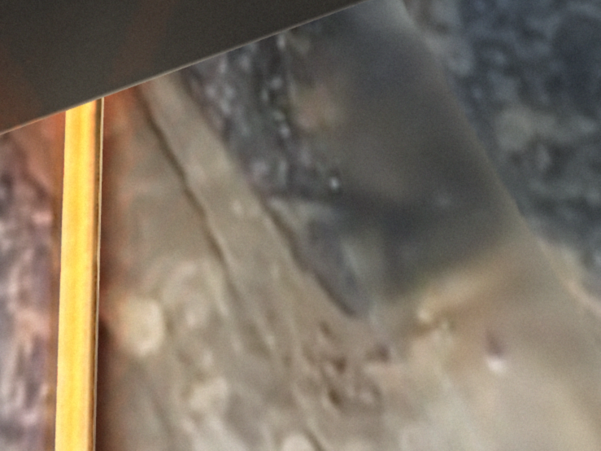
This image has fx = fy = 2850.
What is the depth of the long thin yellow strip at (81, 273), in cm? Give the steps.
Real size ~ 1.3 cm
Edge pixels: (60, 273), (99, 274)
Size in pixels = sqrt((99 - 60)**2 + (274 - 273)**2) = 39 px
Distance from the camera = focal length * real size / size in pixels = 2850 * 1.3 / 39 = 95.0 cm
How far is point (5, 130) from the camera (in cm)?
88.1
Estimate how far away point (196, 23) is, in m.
0.862
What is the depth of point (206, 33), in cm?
87.1
